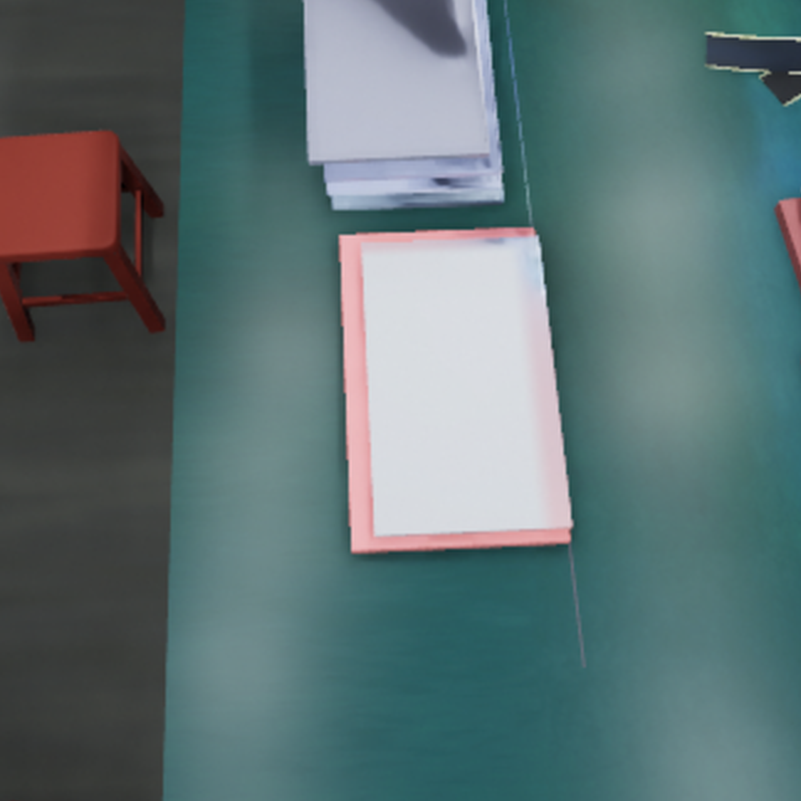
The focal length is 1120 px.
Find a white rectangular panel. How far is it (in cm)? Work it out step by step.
Position in the image: (448, 416)
Endpoints: (459, 240), (472, 533)
Span in pixels = √((472 - 459)² + (533 - 240)²) = 293 px
Actual span ≈ 54.2 cm
Distance from the camera = focal length × actual span / span in pixels = 1120 × 54.2 / 293 = 207.2 cm
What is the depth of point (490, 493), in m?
1.909
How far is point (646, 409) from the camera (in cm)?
201.0
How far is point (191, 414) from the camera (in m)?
2.014
